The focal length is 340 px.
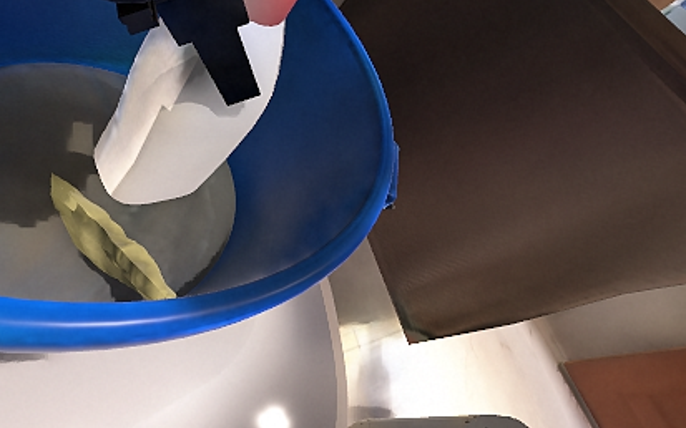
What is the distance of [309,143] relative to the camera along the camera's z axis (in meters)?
0.233

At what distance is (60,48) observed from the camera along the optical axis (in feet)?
0.744

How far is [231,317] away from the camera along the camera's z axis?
0.287 feet

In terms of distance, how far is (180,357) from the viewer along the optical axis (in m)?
0.293

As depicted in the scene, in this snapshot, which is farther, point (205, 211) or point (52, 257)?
point (205, 211)

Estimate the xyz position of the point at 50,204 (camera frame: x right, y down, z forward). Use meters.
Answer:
(-0.192, -0.006, 0.199)

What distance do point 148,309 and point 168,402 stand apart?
25.7 centimetres

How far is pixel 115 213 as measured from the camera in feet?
0.736

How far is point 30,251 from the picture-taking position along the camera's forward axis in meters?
0.185

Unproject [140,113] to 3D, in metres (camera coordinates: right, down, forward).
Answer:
(-0.114, -0.056, 0.171)

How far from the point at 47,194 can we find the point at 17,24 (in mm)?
121

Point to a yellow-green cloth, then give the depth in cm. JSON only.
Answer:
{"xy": [118, 256], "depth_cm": 18.3}

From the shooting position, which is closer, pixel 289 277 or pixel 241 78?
pixel 289 277

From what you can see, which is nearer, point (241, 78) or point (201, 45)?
point (201, 45)

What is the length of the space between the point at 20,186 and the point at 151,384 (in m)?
0.178

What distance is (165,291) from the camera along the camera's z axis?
0.178 meters

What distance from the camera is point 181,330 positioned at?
0.259ft

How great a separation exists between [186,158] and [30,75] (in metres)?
0.156
